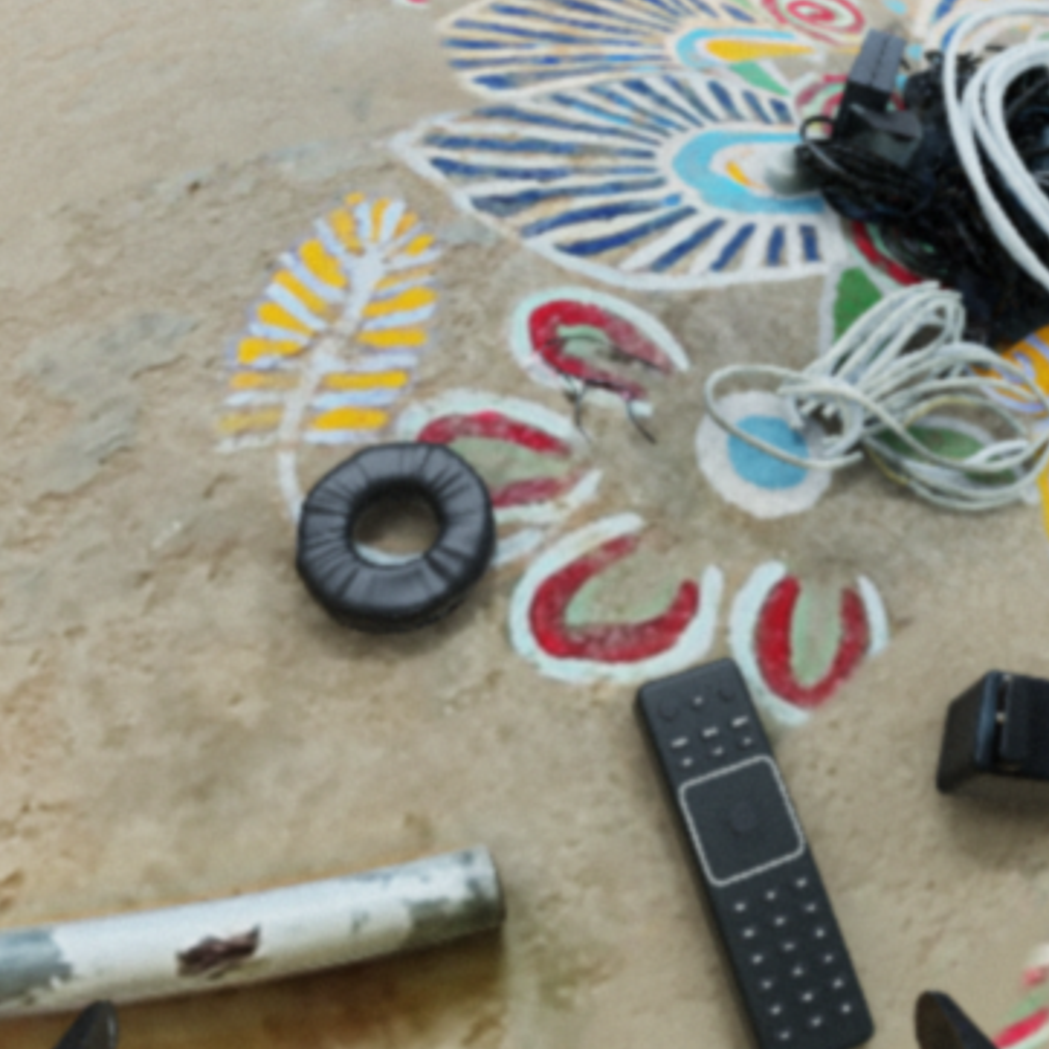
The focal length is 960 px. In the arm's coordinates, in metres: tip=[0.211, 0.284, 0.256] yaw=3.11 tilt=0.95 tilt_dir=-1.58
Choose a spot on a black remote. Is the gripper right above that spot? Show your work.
Black remote: at (728, 757)
Spot straight below the gripper: (501, 983)
Offset right in the image ≈ 0.084 m
Offset up in the image ≈ 0.079 m
Image right, in the arm's axes = (cos(yaw), sin(yaw)) = (cos(3.11), sin(3.11)) = (-1.000, 0.032)
Image up, in the arm's axes = (-sin(yaw), cos(yaw)) = (-0.032, -1.000)
Move = offset right · image right + offset up · image up = 0.084 · (-1.000, 0.032) + 0.079 · (-0.032, -1.000) = (-0.087, -0.076) m
Goal = tip + move = (0.211, 0.284) + (-0.087, -0.076) = (0.124, 0.208) m
Length of the move = √((-0.087)² + (-0.076)²) = 0.116 m
Lined up (within 0.02 m)? 0.116 ≥ 0.02, so no
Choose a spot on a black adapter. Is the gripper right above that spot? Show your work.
Black adapter: at (1004, 722)
Spot straight below the gripper: (501, 983)
Offset right in the image ≈ 0.186 m
Offset up in the image ≈ 0.077 m
Image right, in the arm's axes = (cos(yaw), sin(yaw)) = (cos(3.11), sin(3.11)) = (-1.000, 0.032)
Image up, in the arm's axes = (-sin(yaw), cos(yaw)) = (-0.032, -1.000)
Move = offset right · image right + offset up · image up = 0.186 · (-1.000, 0.032) + 0.077 · (-0.032, -1.000) = (-0.188, -0.071) m
Goal = tip + move = (0.211, 0.284) + (-0.188, -0.071) = (0.023, 0.213) m
Length of the move = √((-0.188)² + (-0.071)²) = 0.201 m
Lined up (within 0.02 m)? 0.201 ≥ 0.02, so no
